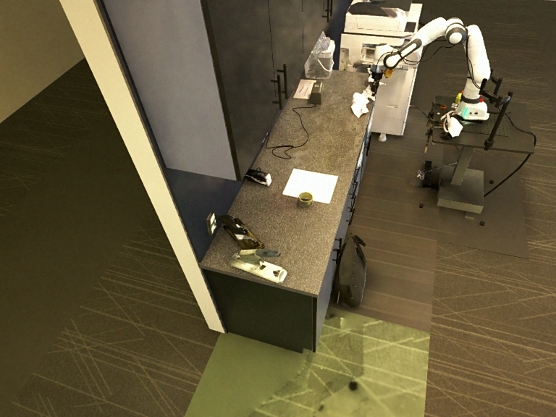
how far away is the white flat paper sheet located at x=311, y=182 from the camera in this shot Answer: Roughly 2.33 metres from the viewpoint.
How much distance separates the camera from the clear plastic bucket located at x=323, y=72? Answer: It's about 3.05 metres away.
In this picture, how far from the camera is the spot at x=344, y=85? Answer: About 3.03 metres from the camera.
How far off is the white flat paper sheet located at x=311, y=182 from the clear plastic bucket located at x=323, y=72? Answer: Estimated: 1.18 metres.
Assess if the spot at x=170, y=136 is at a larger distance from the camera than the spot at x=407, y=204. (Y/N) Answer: N.
